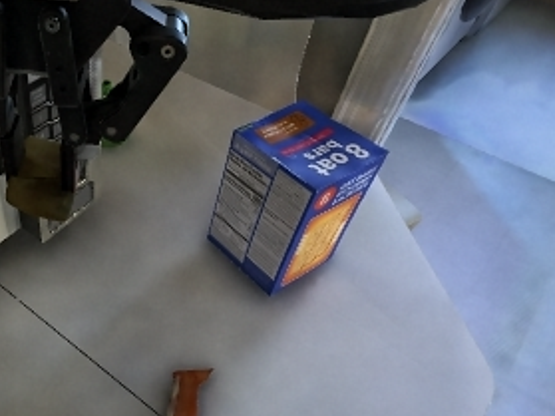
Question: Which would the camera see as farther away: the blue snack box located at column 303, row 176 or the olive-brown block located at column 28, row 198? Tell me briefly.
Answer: That would be the blue snack box.

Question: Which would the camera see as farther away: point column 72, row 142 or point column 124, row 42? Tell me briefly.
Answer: That would be point column 124, row 42.

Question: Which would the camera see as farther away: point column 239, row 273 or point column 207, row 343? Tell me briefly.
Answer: That would be point column 239, row 273.

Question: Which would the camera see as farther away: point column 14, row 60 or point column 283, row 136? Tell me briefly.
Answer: That would be point column 283, row 136.

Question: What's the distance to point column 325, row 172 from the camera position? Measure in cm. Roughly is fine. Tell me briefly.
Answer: Close to 44 cm.

